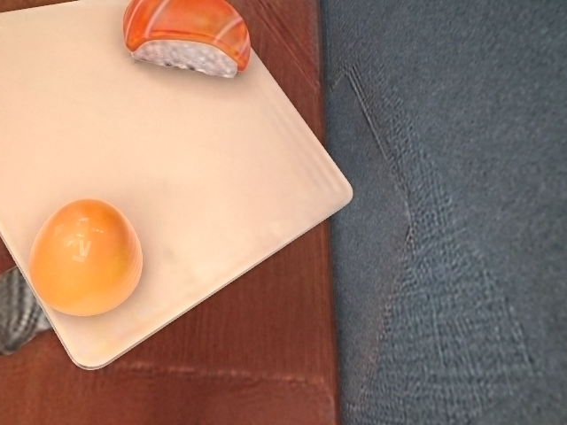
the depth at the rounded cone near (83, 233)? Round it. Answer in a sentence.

The rounded cone near (83, 233) appears at a camera distance of 10 cm.

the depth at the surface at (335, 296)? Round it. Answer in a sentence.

The surface at (335, 296) appears at a camera distance of 32 cm.

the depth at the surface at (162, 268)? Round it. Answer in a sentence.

The surface at (162, 268) appears at a camera distance of 15 cm.

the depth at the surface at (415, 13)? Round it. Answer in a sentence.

The surface at (415, 13) appears at a camera distance of 29 cm.

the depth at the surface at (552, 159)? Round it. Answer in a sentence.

The surface at (552, 159) appears at a camera distance of 18 cm.

